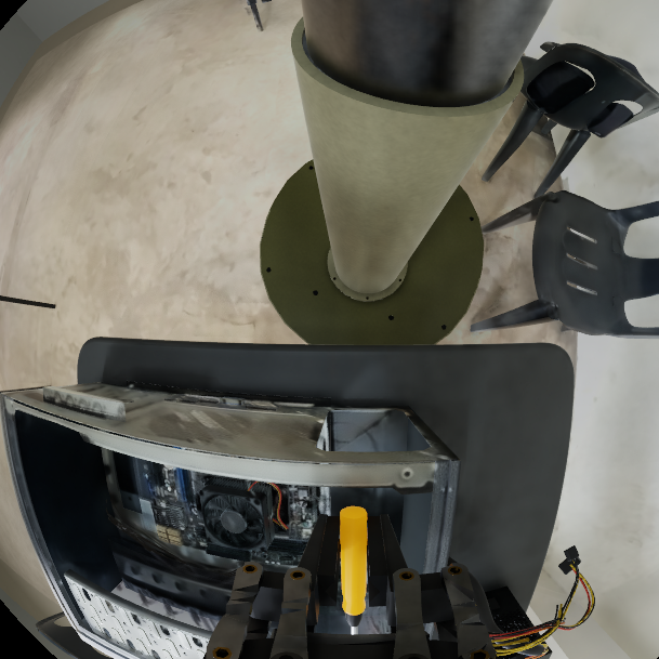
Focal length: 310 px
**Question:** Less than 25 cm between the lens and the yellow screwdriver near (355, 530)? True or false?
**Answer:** True

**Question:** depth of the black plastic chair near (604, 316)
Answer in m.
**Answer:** Approximately 0.620 m

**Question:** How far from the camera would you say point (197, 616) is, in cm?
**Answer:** Approximately 28.3 cm

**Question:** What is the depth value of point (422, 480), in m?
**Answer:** Approximately 0.164 m

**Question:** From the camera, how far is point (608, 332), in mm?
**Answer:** Approximately 600 mm

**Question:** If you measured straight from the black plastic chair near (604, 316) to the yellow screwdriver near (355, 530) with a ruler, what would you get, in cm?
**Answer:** Approximately 88.1 cm

